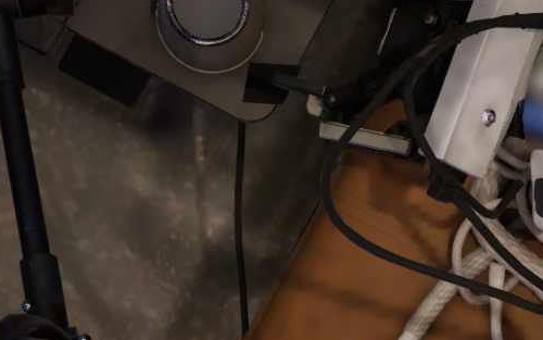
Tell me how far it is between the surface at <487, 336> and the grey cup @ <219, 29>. Best guess: 27 cm.
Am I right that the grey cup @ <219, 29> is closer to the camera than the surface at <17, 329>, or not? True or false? false
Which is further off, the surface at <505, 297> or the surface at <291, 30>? My answer is the surface at <291, 30>.
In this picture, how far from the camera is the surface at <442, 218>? The camera is 203 cm from the surface at <442, 218>.
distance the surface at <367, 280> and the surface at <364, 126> Roughly 10 cm.
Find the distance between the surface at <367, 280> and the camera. It's about 203 cm away.
